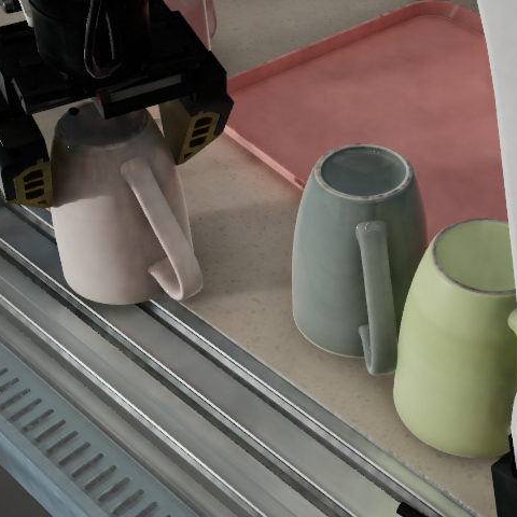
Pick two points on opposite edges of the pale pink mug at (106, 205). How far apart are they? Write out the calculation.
Real size ~ 7.6 cm
Edges: (52, 218), (182, 189)
Size in the image = sqrt((182 - 52)**2 + (218 - 189)**2) = 133 px
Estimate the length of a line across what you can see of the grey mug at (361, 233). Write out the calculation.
Real size ~ 12.0 cm
Edges: (330, 352), (385, 146)
Size in the image = sqrt((385 - 330)**2 + (352 - 146)**2) = 213 px
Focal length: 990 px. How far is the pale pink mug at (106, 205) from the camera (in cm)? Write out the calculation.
Distance from the camera = focal length * real size / size in the image = 990 * 7.6 / 133 = 56.6 cm
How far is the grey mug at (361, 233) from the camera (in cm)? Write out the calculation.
Distance from the camera = focal length * real size / size in the image = 990 * 12.0 / 213 = 55.8 cm
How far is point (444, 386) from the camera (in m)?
0.48
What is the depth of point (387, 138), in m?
0.72
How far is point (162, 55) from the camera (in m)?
0.51
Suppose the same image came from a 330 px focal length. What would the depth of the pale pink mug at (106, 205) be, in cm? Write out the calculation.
Distance from the camera = focal length * real size / size in the image = 330 * 7.6 / 133 = 18.9 cm
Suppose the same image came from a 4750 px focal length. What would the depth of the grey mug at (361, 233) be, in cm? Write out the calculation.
Distance from the camera = focal length * real size / size in the image = 4750 * 12.0 / 213 = 267.6 cm
